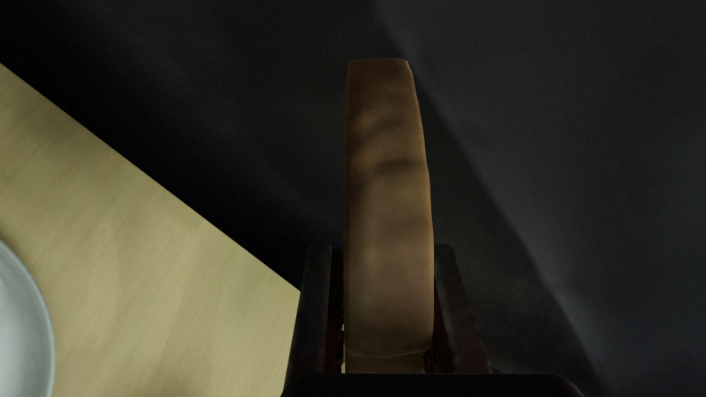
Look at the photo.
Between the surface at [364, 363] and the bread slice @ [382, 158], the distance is 4.4 centimeters.
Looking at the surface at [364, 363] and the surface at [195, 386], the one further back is the surface at [195, 386].
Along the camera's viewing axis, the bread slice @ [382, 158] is 9.9 centimeters out.
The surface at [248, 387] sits 42.3 centimeters from the camera.
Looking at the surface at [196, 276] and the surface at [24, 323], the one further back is the surface at [196, 276].
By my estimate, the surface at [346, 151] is 10.1 centimeters from the camera.
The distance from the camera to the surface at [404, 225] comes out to 9.1 centimeters.
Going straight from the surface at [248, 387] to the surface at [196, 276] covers 11.6 centimeters.
